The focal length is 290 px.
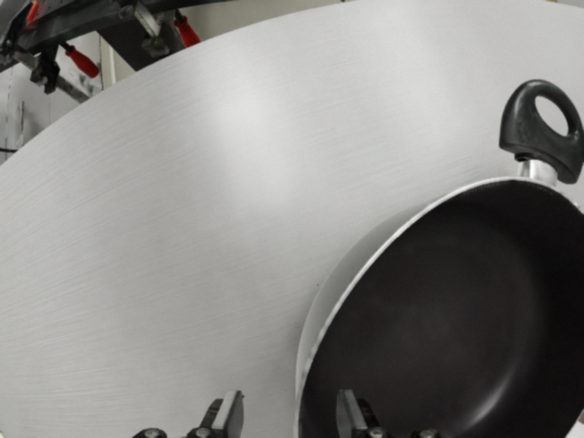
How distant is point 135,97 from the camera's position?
237 mm

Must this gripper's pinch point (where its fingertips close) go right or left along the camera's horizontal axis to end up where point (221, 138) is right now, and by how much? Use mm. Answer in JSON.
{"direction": "left", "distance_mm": 58}

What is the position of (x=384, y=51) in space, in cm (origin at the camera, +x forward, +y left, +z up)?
(23.7, -8.8, 16.0)

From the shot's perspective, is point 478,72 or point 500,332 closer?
point 500,332

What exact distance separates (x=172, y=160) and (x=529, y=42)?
17.72 inches

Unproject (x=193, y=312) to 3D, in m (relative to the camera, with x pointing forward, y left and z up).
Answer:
(0.223, 0.081, -0.077)

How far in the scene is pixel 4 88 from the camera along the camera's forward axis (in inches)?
18.22

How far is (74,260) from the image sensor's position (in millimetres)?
226

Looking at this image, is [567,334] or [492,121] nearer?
[567,334]

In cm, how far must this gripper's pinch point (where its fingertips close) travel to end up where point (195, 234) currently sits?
14.9

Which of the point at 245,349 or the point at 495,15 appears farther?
the point at 495,15

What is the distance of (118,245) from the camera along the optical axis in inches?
8.94

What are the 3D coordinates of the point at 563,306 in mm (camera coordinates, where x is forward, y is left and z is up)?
(168, -237, -76)

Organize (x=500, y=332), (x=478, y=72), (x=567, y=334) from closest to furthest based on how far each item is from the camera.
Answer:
(x=567, y=334) < (x=500, y=332) < (x=478, y=72)

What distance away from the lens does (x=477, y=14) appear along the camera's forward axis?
0.242 metres

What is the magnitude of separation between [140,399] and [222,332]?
119 millimetres

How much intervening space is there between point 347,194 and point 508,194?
0.123 meters

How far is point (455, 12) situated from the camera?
0.793 ft

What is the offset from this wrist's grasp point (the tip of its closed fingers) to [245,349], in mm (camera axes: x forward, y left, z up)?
(92, 37, -13)

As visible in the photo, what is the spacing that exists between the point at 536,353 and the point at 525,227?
0.130 m

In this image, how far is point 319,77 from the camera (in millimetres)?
235

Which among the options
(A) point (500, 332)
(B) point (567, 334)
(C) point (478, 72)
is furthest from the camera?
(C) point (478, 72)

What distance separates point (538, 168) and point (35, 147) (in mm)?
458

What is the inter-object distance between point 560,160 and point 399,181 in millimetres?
131

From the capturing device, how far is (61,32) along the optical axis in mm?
222

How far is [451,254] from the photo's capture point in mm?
221

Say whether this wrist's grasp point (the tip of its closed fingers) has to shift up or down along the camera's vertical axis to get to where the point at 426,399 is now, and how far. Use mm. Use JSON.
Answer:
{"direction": "down", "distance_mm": 71}
